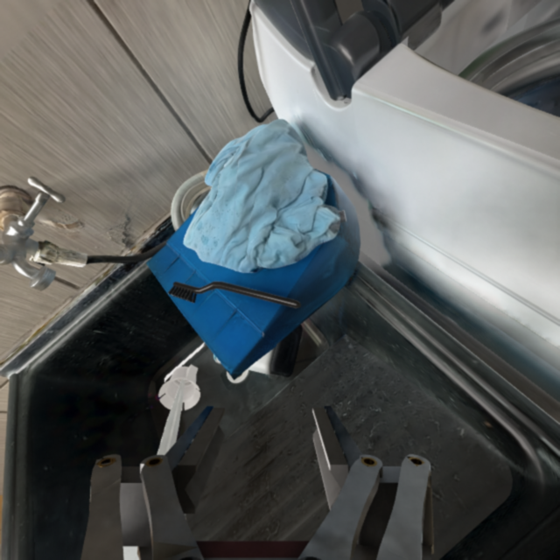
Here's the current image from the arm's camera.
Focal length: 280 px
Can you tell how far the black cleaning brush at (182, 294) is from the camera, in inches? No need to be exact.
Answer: 13 inches
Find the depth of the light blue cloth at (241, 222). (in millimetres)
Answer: 272 millimetres
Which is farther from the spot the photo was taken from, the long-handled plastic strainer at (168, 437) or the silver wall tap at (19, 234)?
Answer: the long-handled plastic strainer
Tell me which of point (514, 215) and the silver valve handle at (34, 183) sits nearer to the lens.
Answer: point (514, 215)
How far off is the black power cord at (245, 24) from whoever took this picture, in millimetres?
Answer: 326 millimetres
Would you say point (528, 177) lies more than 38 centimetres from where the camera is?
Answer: nope
